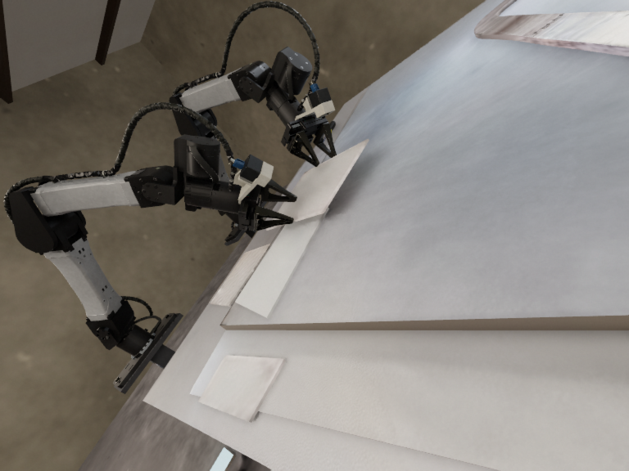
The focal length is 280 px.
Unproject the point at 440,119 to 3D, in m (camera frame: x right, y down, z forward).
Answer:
(0.233, -0.215, 0.517)

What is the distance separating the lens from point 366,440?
228 mm

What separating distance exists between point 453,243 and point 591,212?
105 millimetres

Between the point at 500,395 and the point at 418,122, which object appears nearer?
the point at 500,395

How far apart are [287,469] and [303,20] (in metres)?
0.657

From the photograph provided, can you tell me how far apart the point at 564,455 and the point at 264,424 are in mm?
264

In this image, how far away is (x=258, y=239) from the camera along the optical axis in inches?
31.56

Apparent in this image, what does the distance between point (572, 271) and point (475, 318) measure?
73 millimetres

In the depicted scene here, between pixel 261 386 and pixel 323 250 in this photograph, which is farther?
pixel 323 250

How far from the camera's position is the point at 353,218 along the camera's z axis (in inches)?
18.42

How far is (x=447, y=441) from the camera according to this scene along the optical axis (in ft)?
0.624

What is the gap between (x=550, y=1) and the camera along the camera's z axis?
1.859ft

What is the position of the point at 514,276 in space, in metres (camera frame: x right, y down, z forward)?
(0.159, 0.033, 0.222)

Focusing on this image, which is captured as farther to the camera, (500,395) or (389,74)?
(389,74)

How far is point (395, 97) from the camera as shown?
823mm

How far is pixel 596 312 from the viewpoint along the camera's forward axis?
0.173 m

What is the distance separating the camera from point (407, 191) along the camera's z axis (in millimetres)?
416

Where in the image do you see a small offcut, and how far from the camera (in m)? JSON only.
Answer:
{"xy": [237, 390], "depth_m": 0.371}
